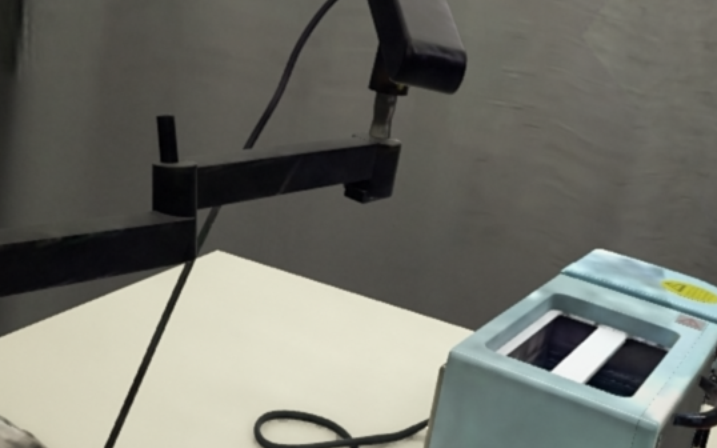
point-to-point distance the surface at <388, 28>–the surface at <229, 314>: 0.9 meters.
distance from the surface at <261, 411> to the surface at <552, 395>: 0.4 meters.
viewer distance to the surface at <27, 420>: 1.1 meters.
estimated depth of the surface at <157, 306>: 1.5 meters.
Euclidean distance the surface at <27, 420> to the surface at <157, 306>: 0.4 meters.
depth at the surface at <388, 28>: 0.6 meters.
range delta the surface at <332, 295> minus the surface at <552, 395>: 0.7 meters.
